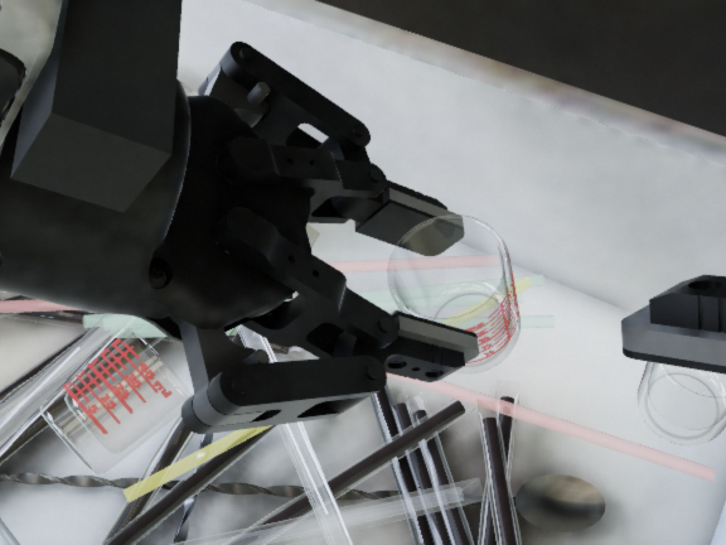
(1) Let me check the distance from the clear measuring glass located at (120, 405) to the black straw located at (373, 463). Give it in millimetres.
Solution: 109 millimeters
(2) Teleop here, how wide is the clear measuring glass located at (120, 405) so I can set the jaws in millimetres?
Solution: 52 millimeters
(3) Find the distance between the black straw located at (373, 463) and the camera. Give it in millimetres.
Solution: 393 millimeters
